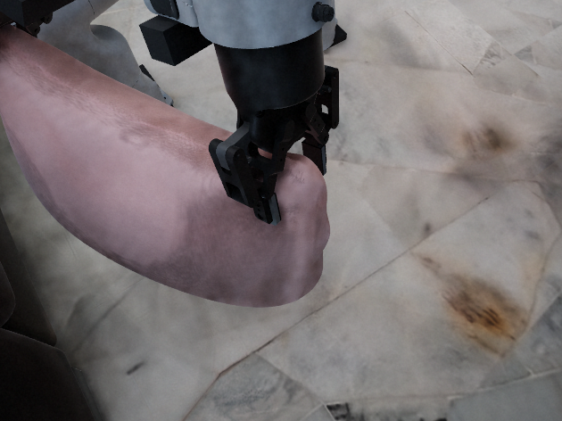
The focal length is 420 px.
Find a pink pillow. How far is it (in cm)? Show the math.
Pixel: (155, 173)
Endpoints: (0, 116), (322, 260)
Apparent size = sqrt((322 - 0)**2 + (260 - 116)**2) = 353 px
Physical size ~ 37.9 cm
Depth = focal length * physical size / apparent size = 420 * 37.9 / 353 = 45.1 cm
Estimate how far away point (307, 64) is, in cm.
28.0
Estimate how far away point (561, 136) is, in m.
1.046
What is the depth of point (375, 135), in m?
1.025
